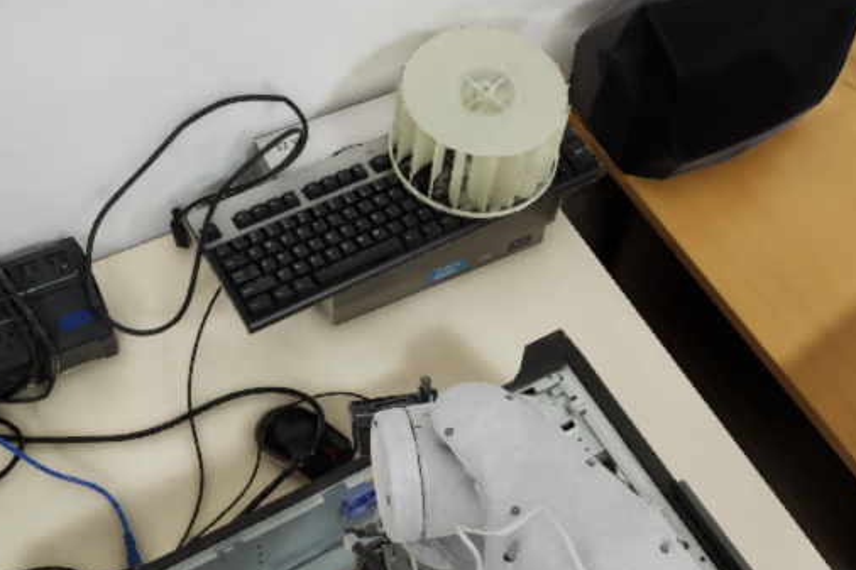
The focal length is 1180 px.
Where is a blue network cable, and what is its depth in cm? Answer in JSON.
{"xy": [136, 562], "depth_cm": 117.4}
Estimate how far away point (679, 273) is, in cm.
170.9
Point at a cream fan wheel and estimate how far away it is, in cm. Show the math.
Pixel: (447, 78)
Endpoints: (396, 102), (561, 141)
Apparent span = √((561 − 396)² + (141 − 102)²) = 170 px
Physical span ≈ 18.7 cm
Distance from the camera = focal length × physical span ÷ apparent span = 1180 × 18.7 ÷ 170 = 129.8 cm
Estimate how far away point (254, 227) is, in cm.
126.6
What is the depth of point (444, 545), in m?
0.690
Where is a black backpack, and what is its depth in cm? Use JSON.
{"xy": [755, 70], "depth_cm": 137.3}
